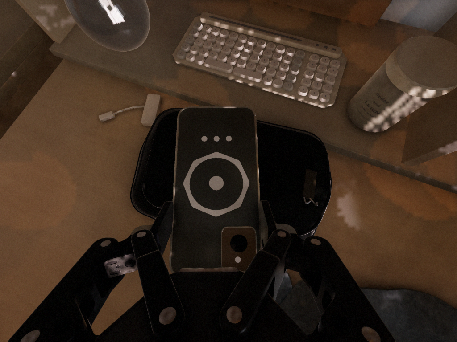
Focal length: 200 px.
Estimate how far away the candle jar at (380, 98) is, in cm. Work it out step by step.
True size: about 6.5 cm
Edges: (364, 84), (402, 118)
Size in pixels = sqrt((402 - 364)^2 + (118 - 84)^2) = 51 px
Depth = focal length * true size / size in pixels = 200 * 6.5 / 51 = 25.5 cm
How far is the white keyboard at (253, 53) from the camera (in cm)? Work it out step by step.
True size: about 27.9 cm
Edges: (185, 33), (340, 80)
Size in pixels = sqrt((340 - 185)^2 + (80 - 33)^2) = 162 px
Depth = focal length * true size / size in pixels = 200 * 27.9 / 162 = 34.4 cm
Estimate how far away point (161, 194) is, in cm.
23.2
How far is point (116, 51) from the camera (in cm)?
35.9
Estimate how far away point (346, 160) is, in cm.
30.4
